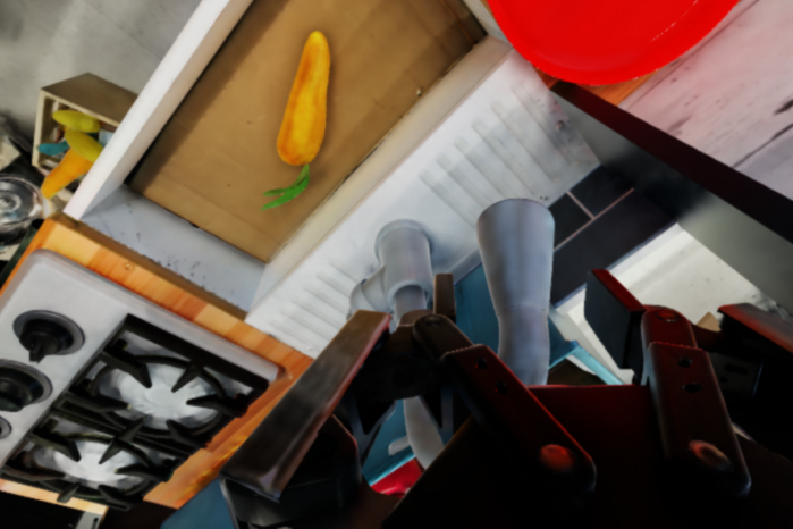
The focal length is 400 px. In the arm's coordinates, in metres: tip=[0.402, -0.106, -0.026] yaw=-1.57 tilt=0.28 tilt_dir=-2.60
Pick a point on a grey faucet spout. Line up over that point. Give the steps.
Grey faucet spout: at (525, 242)
Going straight down, the gripper lands at: (490, 235)
Gap right in the image ≈ 0.008 m
Gap up in the image ≈ 0.012 m
Image right, in the arm's axes = (cos(yaw), sin(yaw)) = (cos(-1.57), sin(-1.57)) = (0.001, -1.000)
Image up, in the arm's axes = (-sin(yaw), cos(yaw)) = (1.000, 0.001)
Move = gap right × image right + gap up × image up = 0.008 × (0.001, -1.000) + 0.012 × (1.000, 0.001) = (0.012, -0.008) m
New position = tip + move = (0.402, -0.106) + (0.012, -0.008) = (0.414, -0.114) m
Distance to move = √(0.012² + (-0.008)²) = 0.014 m
Lined up before the move (within 0.02 m)? 0.014 < 0.02, so yes
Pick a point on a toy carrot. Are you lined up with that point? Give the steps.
Toy carrot: at (297, 143)
Going straight down, the gripper lands at: (490, 235)
Gap right in the image ≈ -0.121 m
Gap up in the image ≈ -0.002 m
Image right, in the arm's axes = (cos(yaw), sin(yaw)) = (cos(-1.57), sin(-1.57)) = (0.001, -1.000)
Image up, in the arm's axes = (-sin(yaw), cos(yaw)) = (1.000, 0.001)
Move = gap right × image right + gap up × image up = -0.121 × (0.001, -1.000) + (-0.002) × (1.000, 0.001) = (-0.002, 0.121) m
New position = tip + move = (0.402, -0.106) + (-0.002, 0.121) = (0.400, 0.015) m
Distance to move = √((-0.002)² + 0.121²) = 0.121 m
Lined up (within 0.02 m)? 0.121 ≥ 0.02, so no
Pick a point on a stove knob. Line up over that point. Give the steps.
Stove knob: at (7, 389)
Going straight down, the gripper lands at: (490, 235)
Gap right in the image ≈ -0.392 m
Gap up in the image ≈ -0.166 m
Image right, in the arm's axes = (cos(yaw), sin(yaw)) = (cos(-1.57), sin(-1.57)) = (0.001, -1.000)
Image up, in the arm's axes = (-sin(yaw), cos(yaw)) = (1.000, 0.001)
Move = gap right × image right + gap up × image up = -0.392 × (0.001, -1.000) + (-0.166) × (1.000, 0.001) = (-0.166, 0.392) m
New position = tip + move = (0.402, -0.106) + (-0.166, 0.392) = (0.236, 0.286) m
Distance to move = √((-0.166)² + 0.392²) = 0.426 m
Lined up before the move (within 0.02 m)? 0.426 ≥ 0.02, so no
